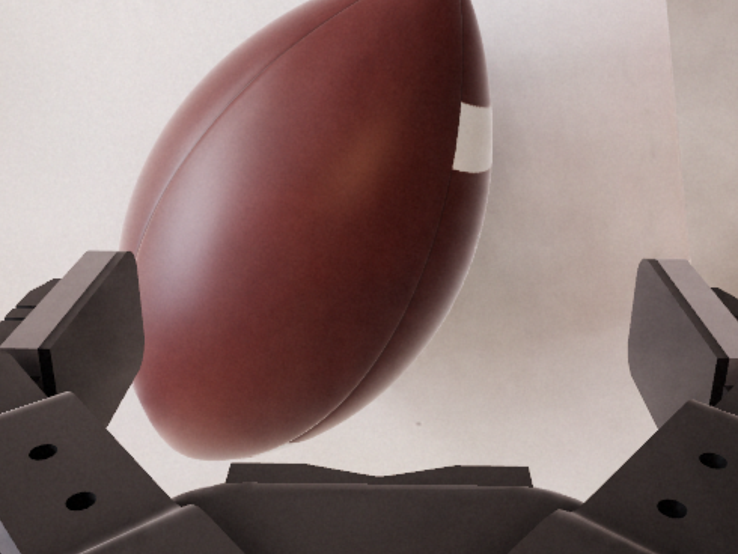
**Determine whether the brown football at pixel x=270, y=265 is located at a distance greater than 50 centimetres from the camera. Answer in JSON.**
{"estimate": false}

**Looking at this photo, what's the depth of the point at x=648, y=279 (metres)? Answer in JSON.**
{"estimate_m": 0.137}

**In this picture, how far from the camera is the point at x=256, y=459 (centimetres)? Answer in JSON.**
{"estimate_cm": 52.5}

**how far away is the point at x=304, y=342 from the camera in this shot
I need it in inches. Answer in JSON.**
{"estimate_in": 12.7}

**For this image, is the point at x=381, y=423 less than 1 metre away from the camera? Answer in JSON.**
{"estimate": true}

